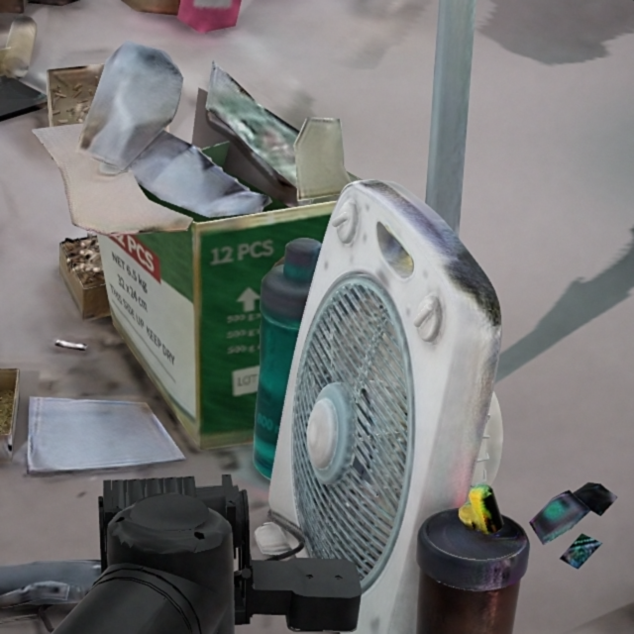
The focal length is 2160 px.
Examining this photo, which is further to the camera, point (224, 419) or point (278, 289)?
point (224, 419)

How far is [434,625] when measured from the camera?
1.659 meters

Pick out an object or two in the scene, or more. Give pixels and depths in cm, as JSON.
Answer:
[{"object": "white paper sheet", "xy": [51, 430], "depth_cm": 214.6}]

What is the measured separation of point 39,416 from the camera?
216.9 centimetres

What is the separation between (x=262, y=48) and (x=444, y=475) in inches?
67.71

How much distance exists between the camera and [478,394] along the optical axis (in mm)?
1674

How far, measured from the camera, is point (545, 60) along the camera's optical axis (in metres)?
3.341

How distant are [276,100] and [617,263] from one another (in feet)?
2.220

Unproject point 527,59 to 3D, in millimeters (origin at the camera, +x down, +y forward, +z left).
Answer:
(-398, 3340, -326)

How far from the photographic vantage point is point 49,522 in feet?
6.553

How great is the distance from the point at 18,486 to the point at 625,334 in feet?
2.495

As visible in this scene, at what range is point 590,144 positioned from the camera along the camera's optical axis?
3012 millimetres

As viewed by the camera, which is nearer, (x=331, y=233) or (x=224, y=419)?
(x=331, y=233)

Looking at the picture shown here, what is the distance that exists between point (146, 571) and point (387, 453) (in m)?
0.510

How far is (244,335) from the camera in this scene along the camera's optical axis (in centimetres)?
210.7

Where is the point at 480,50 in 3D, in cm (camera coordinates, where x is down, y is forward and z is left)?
(-41.7, 337.1, -25.6)

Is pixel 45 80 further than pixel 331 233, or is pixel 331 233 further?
pixel 45 80

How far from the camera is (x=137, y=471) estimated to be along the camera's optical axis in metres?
2.095
